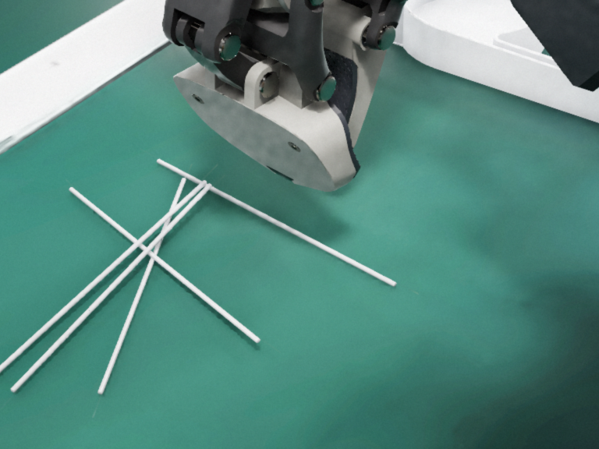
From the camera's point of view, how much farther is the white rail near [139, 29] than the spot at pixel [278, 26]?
about 6.8 inches
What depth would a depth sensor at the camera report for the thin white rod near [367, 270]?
about 16.5 inches
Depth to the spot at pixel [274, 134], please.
about 15.5 inches
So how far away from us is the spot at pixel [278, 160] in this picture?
about 16.3 inches
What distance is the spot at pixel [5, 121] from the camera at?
about 19.3 inches
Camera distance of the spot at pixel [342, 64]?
about 16.4 inches
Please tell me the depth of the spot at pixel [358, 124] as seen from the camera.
about 16.9 inches
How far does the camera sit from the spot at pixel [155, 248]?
about 16.9 inches
